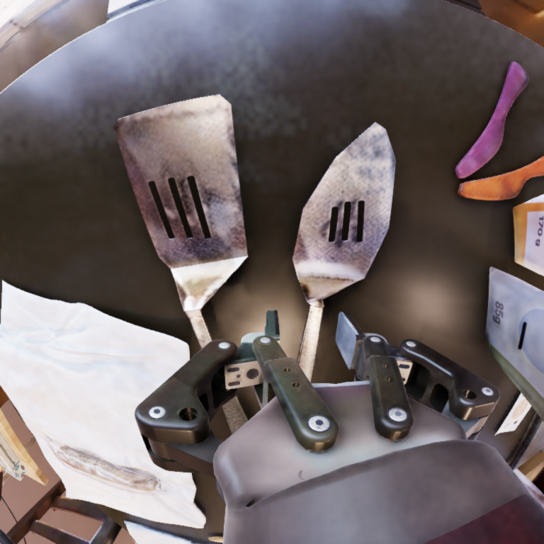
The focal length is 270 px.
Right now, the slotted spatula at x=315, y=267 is 3.7 centimeters from the gripper tips.
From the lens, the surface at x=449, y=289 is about 17.6 centimeters away.
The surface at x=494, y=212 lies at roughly 16.1 centimeters from the camera.
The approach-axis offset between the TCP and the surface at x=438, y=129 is 1.0 centimeters.
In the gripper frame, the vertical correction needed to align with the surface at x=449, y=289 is 1.7 centimeters up.
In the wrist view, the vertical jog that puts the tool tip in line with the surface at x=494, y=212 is 8.2 centimeters up.
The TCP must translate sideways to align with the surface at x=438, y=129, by 9.8 centimeters to the right.
